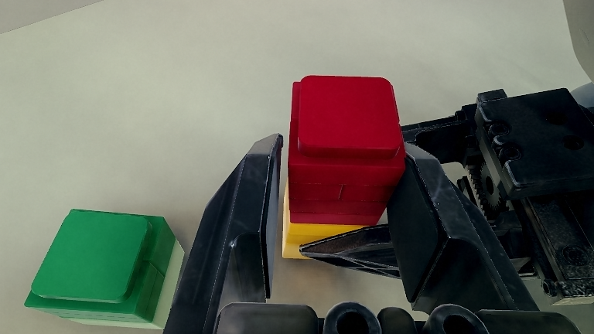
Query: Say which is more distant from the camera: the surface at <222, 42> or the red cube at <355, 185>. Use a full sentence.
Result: Out of the surface at <222, 42> and the red cube at <355, 185>, the one further from the camera is the surface at <222, 42>.
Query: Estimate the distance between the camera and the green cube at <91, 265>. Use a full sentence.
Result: The green cube at <91, 265> appears at a camera distance of 9.4 cm.
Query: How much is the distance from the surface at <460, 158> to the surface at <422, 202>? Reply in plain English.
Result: Straight-line distance, the surface at <460, 158> to the surface at <422, 202>: 9.1 cm.
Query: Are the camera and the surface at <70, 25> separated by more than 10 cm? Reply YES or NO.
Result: YES
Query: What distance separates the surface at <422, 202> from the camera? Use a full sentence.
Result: In this image, the depth of the surface at <422, 202> is roughly 6.9 cm.
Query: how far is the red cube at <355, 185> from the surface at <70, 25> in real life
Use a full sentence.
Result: The actual distance between the surface at <70, 25> and the red cube at <355, 185> is close to 24.4 cm.
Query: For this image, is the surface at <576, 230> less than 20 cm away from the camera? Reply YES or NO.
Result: YES
